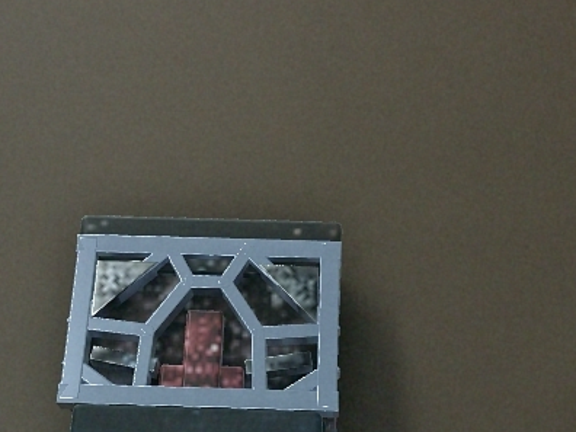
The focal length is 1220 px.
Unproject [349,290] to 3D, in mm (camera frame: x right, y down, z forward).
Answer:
(9, 11, 180)

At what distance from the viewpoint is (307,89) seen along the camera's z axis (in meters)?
0.188

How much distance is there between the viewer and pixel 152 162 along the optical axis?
18.5cm

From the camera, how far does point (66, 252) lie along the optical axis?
0.595ft

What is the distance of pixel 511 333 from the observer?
17.9 cm

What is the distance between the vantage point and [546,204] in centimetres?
18.4

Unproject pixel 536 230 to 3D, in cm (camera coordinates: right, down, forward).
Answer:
(3.7, 0.2, 18.3)

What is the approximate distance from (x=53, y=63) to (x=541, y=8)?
0.077 metres

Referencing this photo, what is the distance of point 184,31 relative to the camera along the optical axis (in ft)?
0.625

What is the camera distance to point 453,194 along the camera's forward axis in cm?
18.4

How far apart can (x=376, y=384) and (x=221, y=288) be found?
0.034 m

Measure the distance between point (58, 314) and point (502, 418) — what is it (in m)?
0.066

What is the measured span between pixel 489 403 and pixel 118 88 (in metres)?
0.074

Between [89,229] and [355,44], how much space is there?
56 millimetres

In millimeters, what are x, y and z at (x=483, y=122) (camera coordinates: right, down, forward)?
(30, -14, 187)

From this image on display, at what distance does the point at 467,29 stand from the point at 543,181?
1.06 inches

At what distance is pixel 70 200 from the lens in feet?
0.602

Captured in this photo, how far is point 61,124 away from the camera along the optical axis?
7.35 inches
